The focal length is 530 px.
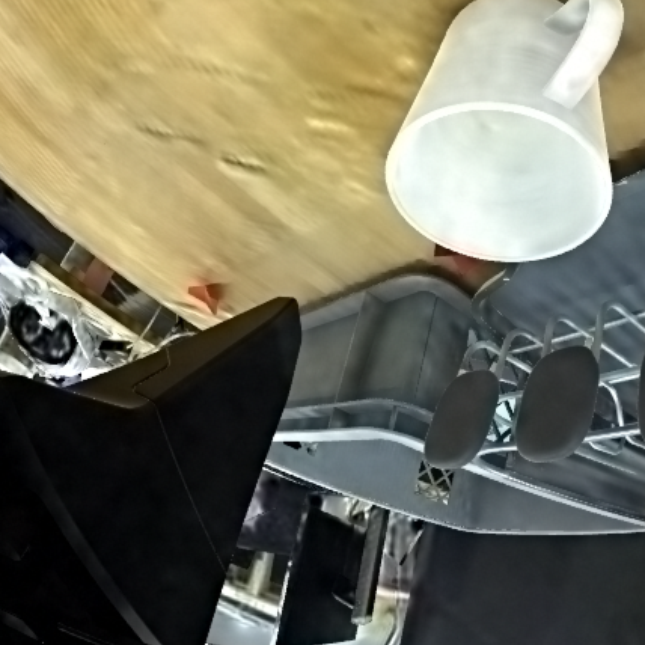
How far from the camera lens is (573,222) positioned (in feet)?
0.54

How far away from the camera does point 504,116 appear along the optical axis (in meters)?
0.21

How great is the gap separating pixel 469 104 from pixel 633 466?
402 millimetres

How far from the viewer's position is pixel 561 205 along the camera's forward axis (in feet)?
0.57

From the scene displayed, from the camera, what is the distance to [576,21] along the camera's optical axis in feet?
0.43

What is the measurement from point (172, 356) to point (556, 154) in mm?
171

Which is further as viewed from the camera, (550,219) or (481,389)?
(481,389)

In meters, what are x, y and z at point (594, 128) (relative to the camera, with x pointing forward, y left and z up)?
(0.130, -0.077, 0.054)

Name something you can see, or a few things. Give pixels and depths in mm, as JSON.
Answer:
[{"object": "white cup", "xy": [492, 88], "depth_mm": 129}]

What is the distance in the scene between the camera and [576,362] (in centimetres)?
21.7

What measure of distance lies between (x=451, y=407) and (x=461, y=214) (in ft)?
0.39

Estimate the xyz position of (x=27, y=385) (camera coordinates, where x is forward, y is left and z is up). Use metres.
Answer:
(0.048, 0.029, -0.007)

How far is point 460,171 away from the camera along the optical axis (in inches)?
7.75

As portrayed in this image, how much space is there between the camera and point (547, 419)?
0.696 feet

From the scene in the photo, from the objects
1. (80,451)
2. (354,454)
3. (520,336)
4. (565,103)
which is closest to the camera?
(80,451)

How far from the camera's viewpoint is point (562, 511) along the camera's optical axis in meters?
0.57

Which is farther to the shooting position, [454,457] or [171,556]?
[454,457]

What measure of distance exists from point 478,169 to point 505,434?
0.745 ft
